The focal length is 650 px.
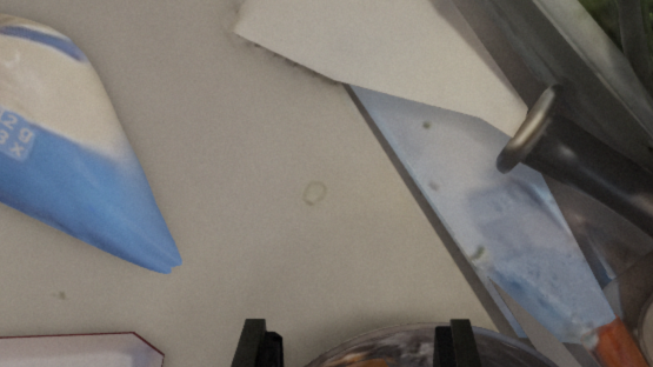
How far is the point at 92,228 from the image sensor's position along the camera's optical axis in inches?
12.23

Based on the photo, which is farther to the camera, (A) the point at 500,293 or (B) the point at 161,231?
(A) the point at 500,293

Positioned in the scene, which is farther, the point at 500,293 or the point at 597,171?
the point at 500,293

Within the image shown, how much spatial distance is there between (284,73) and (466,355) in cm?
22.8

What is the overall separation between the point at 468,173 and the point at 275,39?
4.93 inches

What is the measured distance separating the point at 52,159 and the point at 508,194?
0.23 metres

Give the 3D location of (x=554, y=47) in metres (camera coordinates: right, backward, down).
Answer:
(0.111, -0.312, -0.066)

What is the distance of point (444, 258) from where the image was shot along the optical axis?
0.33 meters

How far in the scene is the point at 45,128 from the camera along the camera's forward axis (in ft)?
0.98

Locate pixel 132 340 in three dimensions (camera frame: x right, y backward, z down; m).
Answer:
(-0.093, -0.320, 0.076)

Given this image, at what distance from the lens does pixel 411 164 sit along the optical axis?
14.11 inches

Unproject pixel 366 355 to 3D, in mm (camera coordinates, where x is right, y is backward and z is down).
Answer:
(19, -306, 82)

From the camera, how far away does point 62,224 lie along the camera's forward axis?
0.31 metres

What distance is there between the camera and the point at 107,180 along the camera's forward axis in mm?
306

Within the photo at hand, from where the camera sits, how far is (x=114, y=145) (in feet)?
1.02

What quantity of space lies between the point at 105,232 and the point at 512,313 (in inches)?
8.33

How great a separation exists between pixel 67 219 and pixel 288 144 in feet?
0.35

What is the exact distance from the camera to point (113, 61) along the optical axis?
319 millimetres

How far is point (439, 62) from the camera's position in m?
0.32

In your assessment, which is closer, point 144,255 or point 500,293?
point 144,255

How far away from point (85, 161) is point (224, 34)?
0.09 m
